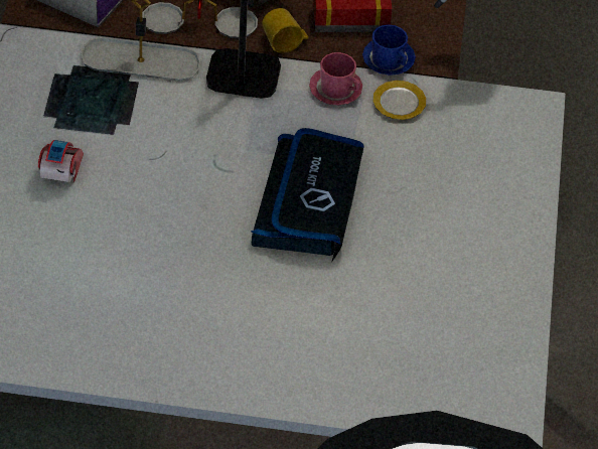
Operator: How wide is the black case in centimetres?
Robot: 15
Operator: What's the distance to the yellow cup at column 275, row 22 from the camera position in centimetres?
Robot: 433
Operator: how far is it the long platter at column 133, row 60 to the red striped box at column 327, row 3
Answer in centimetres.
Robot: 36
